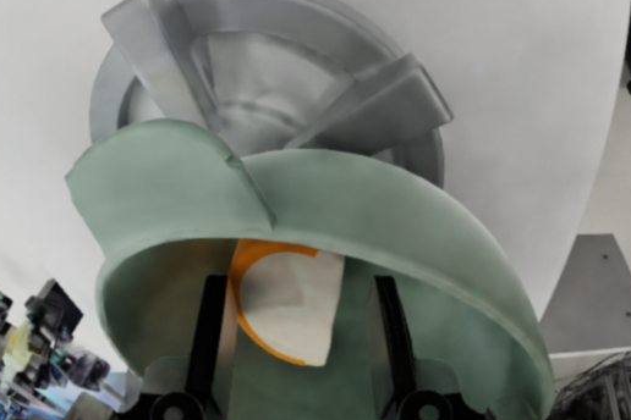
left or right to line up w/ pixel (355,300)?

right

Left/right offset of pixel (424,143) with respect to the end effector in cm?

3.7 to the right

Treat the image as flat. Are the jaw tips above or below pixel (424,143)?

below

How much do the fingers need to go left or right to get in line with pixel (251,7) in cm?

1.3 to the left

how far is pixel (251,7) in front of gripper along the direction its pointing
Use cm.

3.4

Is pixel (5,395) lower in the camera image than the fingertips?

yes

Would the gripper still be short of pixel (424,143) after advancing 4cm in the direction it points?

no

